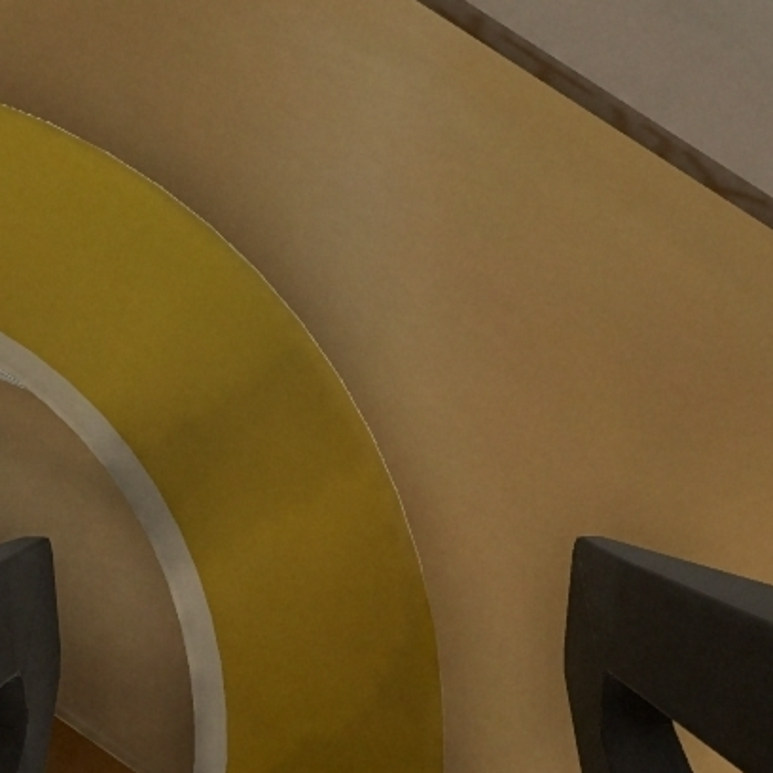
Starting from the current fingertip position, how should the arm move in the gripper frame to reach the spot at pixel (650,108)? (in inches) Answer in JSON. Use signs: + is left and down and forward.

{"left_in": -3.5, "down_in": -0.3, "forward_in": 9.3}

